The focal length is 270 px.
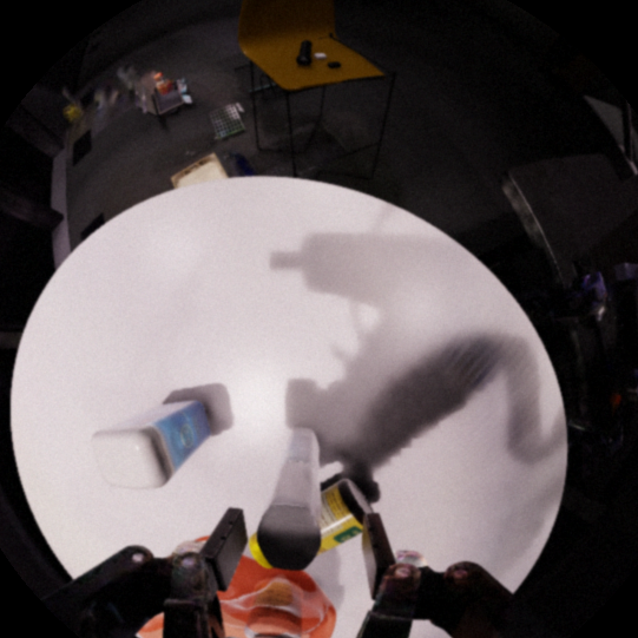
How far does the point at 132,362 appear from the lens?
0.217 meters

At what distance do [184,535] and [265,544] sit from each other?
0.210 metres

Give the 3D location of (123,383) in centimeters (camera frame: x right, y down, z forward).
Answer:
(-20.0, 6.2, 21.4)

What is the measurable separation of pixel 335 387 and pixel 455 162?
182.9 cm

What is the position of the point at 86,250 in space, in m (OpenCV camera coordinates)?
(-0.283, -0.090, 0.231)

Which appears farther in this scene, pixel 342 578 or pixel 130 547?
pixel 342 578

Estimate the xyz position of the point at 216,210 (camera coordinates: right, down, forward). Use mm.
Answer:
(-100, -107, 233)

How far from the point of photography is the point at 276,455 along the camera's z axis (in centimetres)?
20.8

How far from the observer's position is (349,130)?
138.2cm

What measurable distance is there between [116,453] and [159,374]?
0.109m

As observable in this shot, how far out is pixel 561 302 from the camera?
248 mm

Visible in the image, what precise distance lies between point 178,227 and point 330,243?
153 mm

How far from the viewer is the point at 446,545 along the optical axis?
19.4 centimetres

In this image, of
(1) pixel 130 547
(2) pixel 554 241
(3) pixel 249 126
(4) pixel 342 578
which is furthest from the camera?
(3) pixel 249 126

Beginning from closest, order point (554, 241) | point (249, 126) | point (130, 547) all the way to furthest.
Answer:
point (130, 547), point (554, 241), point (249, 126)

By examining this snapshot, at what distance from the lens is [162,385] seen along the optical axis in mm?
214

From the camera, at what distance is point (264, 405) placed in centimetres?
21.3

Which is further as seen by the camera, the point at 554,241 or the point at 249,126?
the point at 249,126

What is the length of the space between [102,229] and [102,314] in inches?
4.20

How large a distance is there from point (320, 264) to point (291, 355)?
81 mm

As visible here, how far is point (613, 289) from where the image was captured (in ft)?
0.746

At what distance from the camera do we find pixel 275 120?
1382 mm

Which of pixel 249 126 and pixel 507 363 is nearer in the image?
pixel 507 363
